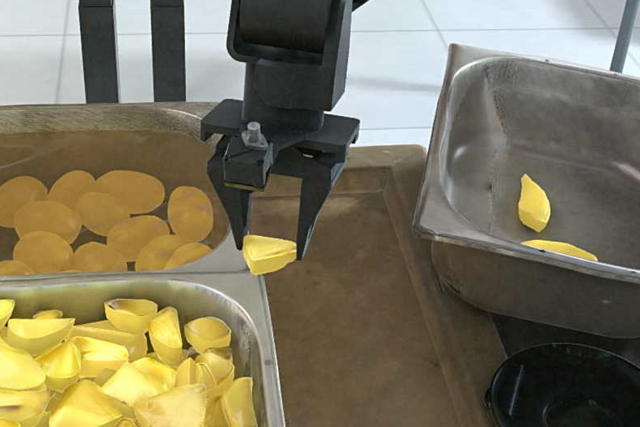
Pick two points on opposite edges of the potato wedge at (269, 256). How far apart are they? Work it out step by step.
Physical span ≈ 2.5 cm
Opposite edges: (269, 237), (269, 271)
Span in the image = 271 − 237 = 34 px
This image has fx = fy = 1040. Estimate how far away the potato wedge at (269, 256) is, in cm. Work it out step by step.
Depth = focal length × physical span ÷ span in the image = 1040 × 2.5 ÷ 34 = 76.5 cm
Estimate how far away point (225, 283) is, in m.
0.79
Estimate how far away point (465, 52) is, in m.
1.07
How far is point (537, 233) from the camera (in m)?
1.00
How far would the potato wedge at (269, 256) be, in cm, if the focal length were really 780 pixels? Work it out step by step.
Depth = focal length × physical span ÷ span in the image = 780 × 2.5 ÷ 34 = 57.4 cm
